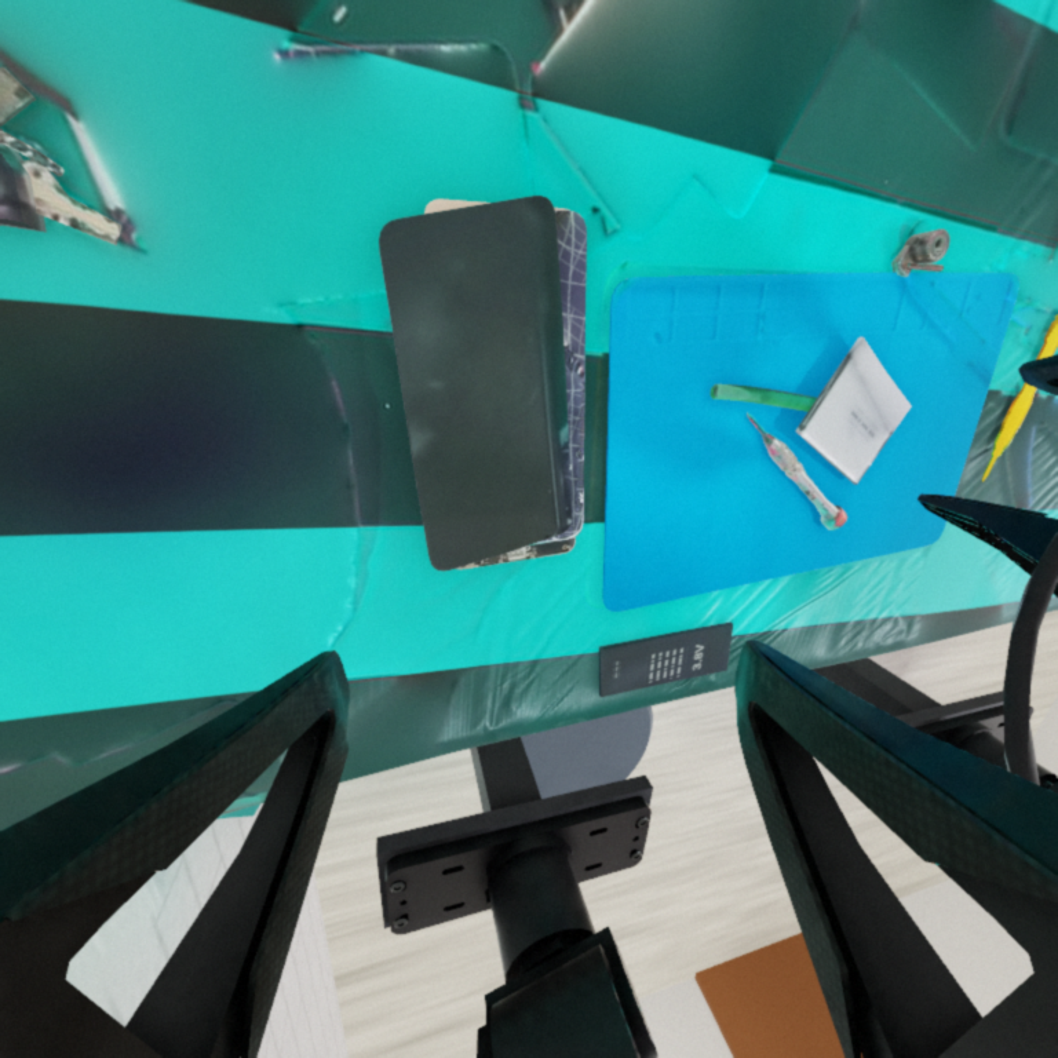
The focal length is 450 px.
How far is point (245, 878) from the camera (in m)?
0.076
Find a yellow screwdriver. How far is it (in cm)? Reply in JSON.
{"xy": [1018, 416], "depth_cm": 32.9}
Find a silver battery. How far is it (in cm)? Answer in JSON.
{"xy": [857, 430], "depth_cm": 28.5}
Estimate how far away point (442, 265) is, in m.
0.183
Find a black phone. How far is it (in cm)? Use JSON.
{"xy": [500, 369], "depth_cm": 20.4}
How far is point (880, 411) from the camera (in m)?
0.286
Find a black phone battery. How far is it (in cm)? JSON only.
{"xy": [619, 675], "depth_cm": 31.5}
